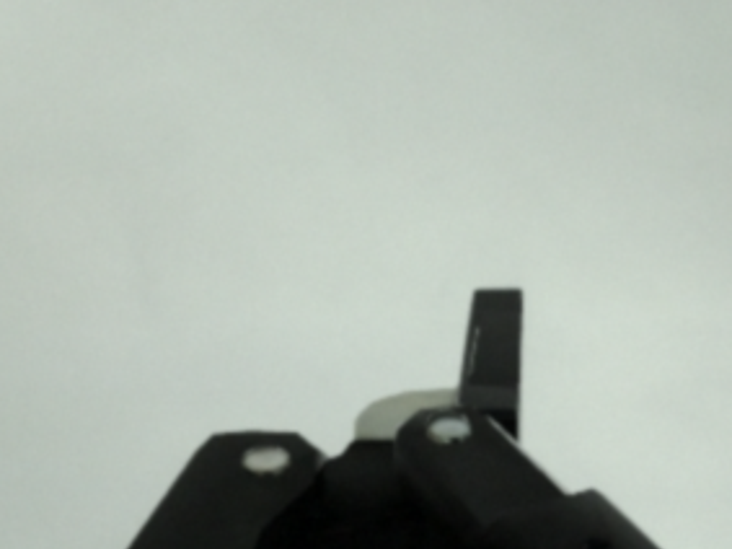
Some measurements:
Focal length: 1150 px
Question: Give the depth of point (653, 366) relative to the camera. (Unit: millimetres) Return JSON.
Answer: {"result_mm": 298}

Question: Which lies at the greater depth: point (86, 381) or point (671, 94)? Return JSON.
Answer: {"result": "point (86, 381)"}

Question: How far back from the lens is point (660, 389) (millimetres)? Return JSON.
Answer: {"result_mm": 303}

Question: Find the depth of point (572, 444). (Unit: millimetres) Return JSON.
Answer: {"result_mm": 316}

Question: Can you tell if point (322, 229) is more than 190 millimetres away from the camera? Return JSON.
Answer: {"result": true}

